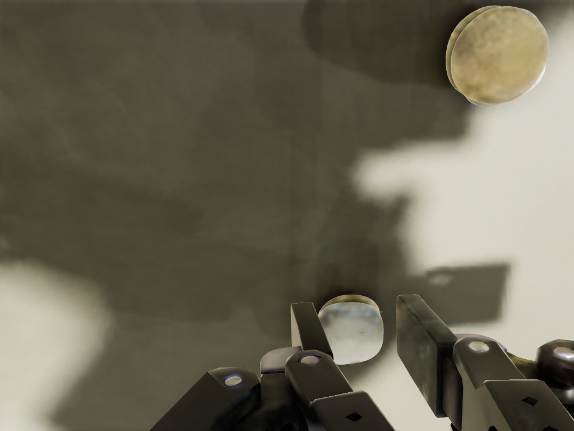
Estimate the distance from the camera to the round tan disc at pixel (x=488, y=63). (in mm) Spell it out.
one hundred twenty-seven millimetres
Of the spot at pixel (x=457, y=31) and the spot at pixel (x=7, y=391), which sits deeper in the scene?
the spot at pixel (x=7, y=391)
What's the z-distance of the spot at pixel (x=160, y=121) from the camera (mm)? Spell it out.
one hundred fifty millimetres
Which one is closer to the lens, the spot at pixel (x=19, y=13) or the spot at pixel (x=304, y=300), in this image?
the spot at pixel (x=19, y=13)
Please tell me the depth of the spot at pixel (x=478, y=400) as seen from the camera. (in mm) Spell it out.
one hundred eight millimetres
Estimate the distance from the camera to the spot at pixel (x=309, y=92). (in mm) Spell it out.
one hundred fifty-one millimetres
